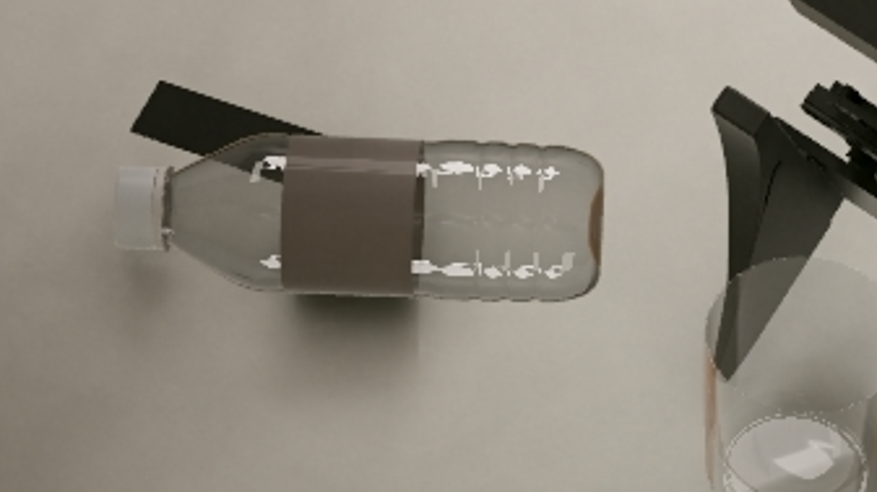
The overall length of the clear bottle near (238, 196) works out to 0.5 ft.
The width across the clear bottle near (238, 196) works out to 0.2 ft.
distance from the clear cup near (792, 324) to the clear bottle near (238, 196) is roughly 0.7 ft
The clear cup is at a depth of 4.7 ft.
